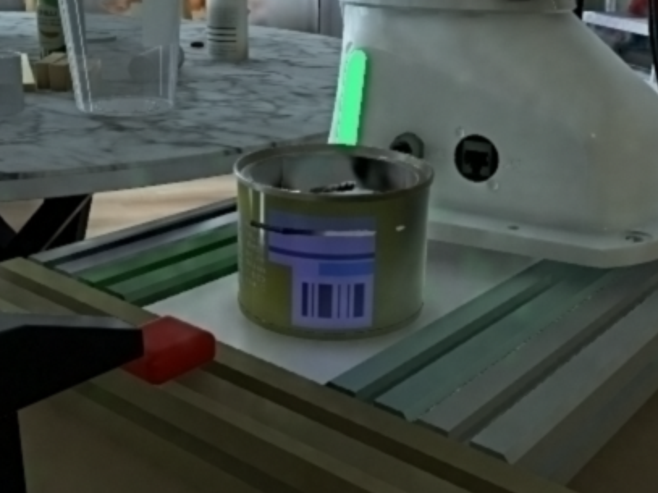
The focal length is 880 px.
From this vantage point, how far off is the white jar near 223,49? Measure in cm. Round it.
=> 105 centimetres.
From this vantage point, how far off is point 495,131? Measure in cm. Round it.
=> 42 centimetres.
From this vantage point, how far off is the large plastic cup near 105,26? Measure in cm. Round it.
=> 72 centimetres.
From this vantage point, how far off is point 447,320? Measure in cm. Round it.
=> 36 centimetres.
From this vantage point, how far off is point 317,94? Measure in cm. Round it.
=> 88 centimetres.
